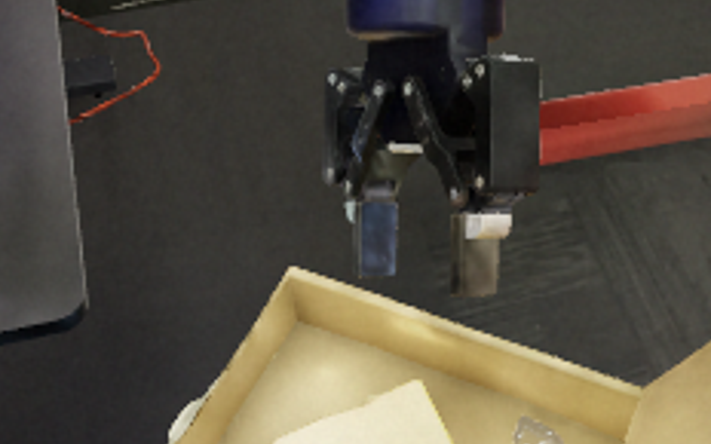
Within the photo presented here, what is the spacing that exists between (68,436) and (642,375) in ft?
2.75

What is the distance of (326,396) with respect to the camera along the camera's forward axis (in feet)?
2.52

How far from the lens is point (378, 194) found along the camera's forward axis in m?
0.61

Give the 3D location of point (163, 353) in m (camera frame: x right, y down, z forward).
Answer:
(-0.285, 0.198, 1.878)

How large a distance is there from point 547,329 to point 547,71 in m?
0.58

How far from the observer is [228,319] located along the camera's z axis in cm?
191.0

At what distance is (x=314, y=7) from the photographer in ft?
7.79

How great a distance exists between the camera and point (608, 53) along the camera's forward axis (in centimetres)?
225.0

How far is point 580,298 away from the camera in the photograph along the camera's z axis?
1891mm

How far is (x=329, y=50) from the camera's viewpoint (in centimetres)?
229.4

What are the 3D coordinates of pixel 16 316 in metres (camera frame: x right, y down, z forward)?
(-0.259, 0.073, 0.976)

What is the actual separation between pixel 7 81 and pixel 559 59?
1.31 meters

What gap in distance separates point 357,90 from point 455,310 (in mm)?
1311

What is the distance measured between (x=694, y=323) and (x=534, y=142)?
141.8cm

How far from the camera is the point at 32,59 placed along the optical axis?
117.0 cm

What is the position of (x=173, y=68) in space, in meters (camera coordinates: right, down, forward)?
(-0.332, -0.283, 2.283)

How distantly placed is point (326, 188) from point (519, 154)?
1.56 metres

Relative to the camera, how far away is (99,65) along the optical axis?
7.197ft
